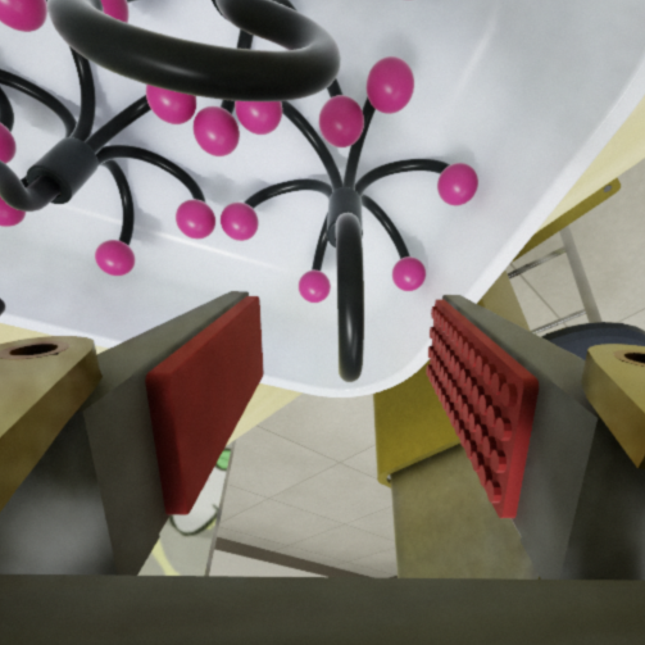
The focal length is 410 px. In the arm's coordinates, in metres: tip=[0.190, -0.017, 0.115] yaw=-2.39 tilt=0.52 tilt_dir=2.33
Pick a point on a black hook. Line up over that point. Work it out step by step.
Black hook: at (390, 99)
Spot straight below the gripper: (345, 276)
Error right in the image ≈ 0.018 m
Error up in the image ≈ 0.022 m
Image right, in the arm's axes = (cos(yaw), sin(yaw)) = (cos(-2.39), sin(-2.39)) = (-0.731, -0.683)
Image up, in the arm's axes = (-sin(yaw), cos(yaw)) = (0.683, -0.731)
Move = error right · image right + error up · image up = 0.018 · (-0.731, -0.683) + 0.022 · (0.683, -0.731) = (0.002, -0.028) m
Goal = tip + move = (0.190, -0.017) + (0.002, -0.028) = (0.192, -0.045) m
Length of the move = √(0.002² + (-0.028)²) = 0.028 m
Lined up already (within 0.02 m)? 0.028 ≥ 0.02, so no
